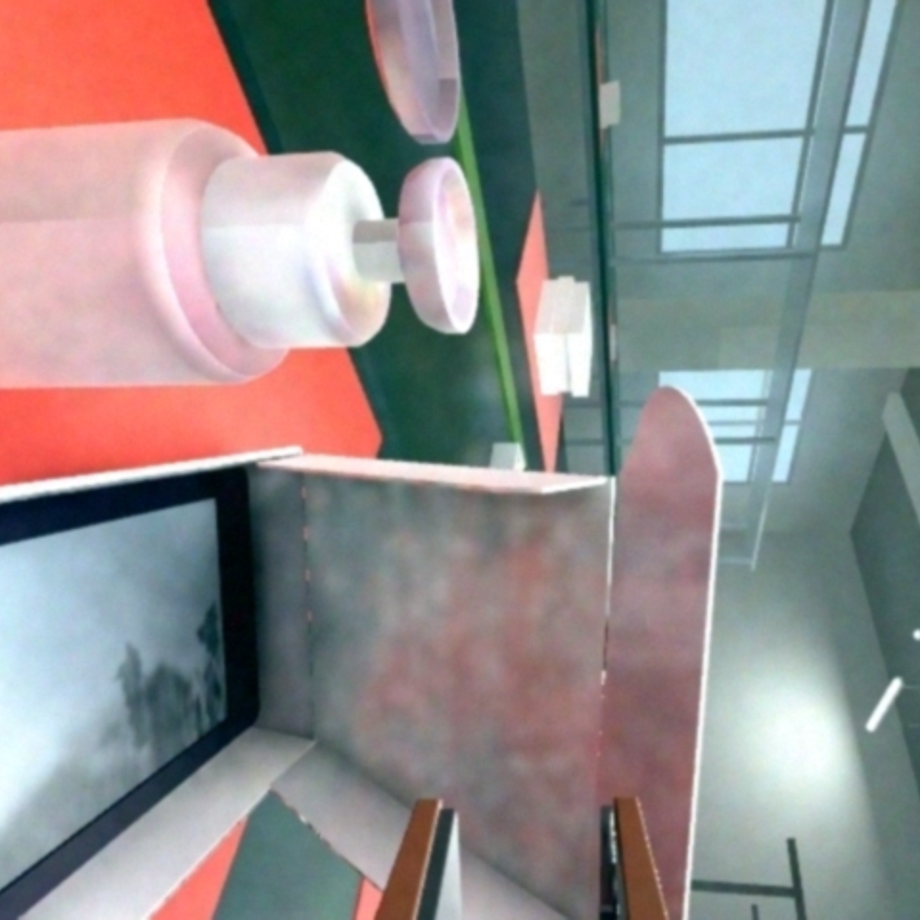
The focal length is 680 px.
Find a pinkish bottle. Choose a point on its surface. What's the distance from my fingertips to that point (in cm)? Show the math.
Where the fingertips would meet: at (528, 858), depth: about 12.7 cm
Pinkish bottle: at (60, 286), depth: about 13.6 cm
Forward = object depth - fingertip depth = 13.6 - 12.7 = 0.9 cm
Right of the fingertips: about -9.5 cm
Down from the fingertips: about -11.0 cm
Distance = sqrt(forward^2 + right^2 + down^2) = sqrt(0.9^2 + (-9.5)^2 + (-11.0)^2) = 14.6 cm
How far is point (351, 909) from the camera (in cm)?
43.0
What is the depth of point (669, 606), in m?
0.176
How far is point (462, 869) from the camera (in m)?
0.218
